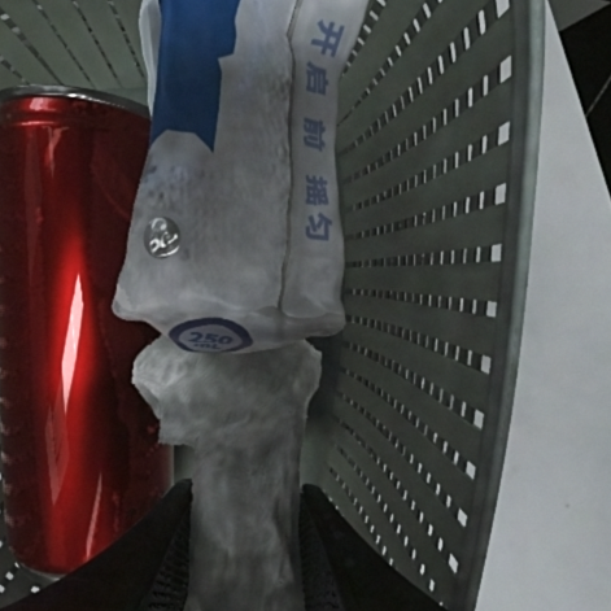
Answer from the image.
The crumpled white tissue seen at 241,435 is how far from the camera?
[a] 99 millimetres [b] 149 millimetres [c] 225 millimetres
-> a
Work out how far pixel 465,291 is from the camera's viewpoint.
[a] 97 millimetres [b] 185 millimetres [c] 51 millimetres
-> a
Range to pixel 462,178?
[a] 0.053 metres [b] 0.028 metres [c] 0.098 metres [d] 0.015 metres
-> c
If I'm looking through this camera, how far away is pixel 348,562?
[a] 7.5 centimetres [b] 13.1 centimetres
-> a
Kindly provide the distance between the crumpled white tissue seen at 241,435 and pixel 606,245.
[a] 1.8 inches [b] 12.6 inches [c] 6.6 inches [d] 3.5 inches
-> c
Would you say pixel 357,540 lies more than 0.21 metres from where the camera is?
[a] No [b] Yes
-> a
